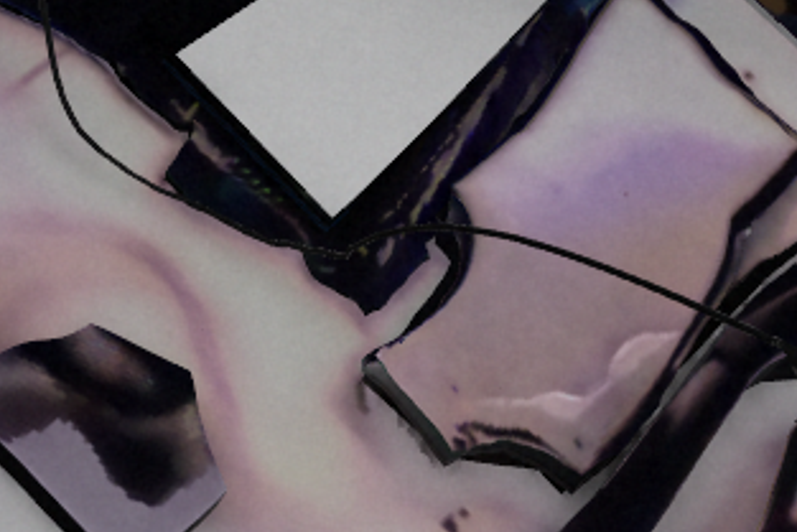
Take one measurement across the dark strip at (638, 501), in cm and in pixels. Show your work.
True size ≈ 7.3 cm
Endpoints: (608, 474), (659, 521)
Size in the image = sqrt((659 - 608)^2 + (521 - 474)^2) = 69 px
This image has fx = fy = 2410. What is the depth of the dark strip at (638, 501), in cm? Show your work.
Depth = focal length * true size / size in the image = 2410 * 7.3 / 69 = 255.0 cm
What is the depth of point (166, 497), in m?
2.360
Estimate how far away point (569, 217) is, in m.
2.663
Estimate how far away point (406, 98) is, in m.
2.656
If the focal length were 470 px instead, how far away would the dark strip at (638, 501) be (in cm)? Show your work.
Depth = focal length * true size / size in the image = 470 * 7.3 / 69 = 49.7 cm
